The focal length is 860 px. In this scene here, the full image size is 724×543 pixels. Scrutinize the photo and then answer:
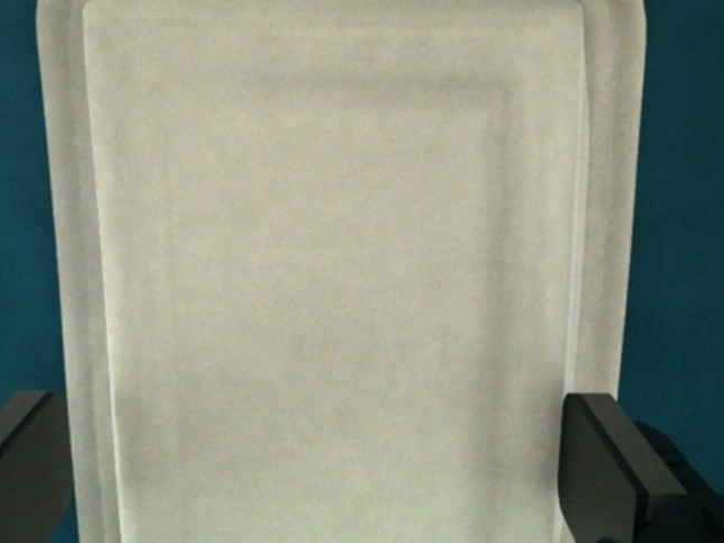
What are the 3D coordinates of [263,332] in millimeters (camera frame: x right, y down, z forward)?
(-17, 10, 143)

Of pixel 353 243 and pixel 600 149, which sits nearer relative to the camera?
pixel 353 243

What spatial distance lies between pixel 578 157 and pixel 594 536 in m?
0.062

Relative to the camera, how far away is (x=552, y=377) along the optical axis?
0.146 metres

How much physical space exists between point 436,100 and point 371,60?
0.039ft

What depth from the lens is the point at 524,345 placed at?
0.144 metres

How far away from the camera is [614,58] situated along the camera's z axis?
0.175 meters

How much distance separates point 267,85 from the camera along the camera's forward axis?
13.3 cm

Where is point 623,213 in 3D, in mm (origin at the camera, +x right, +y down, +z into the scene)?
(57, -13, 188)

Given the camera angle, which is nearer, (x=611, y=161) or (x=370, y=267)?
(x=370, y=267)

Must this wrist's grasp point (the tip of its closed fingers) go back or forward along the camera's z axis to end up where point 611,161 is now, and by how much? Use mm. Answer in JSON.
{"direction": "forward", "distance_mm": 31}

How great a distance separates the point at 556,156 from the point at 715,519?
0.059m

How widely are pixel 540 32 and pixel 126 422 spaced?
9.3cm

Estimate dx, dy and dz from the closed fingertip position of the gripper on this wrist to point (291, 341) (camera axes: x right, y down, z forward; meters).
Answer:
(-0.004, -0.017, -0.010)

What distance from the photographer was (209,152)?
0.136 meters

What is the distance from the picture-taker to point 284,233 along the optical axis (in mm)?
139

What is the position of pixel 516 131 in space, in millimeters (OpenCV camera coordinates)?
(24, -22, 135)

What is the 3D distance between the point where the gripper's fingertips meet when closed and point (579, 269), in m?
0.063

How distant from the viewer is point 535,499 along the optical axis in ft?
0.496

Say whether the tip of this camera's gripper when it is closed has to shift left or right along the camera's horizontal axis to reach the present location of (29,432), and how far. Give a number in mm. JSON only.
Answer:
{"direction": "left", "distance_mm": 42}

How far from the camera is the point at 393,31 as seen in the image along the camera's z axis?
0.130 m

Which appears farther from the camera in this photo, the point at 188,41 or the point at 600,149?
the point at 600,149

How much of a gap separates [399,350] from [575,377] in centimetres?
6.3

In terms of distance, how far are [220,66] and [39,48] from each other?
0.218 ft

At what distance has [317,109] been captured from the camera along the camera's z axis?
0.134 meters
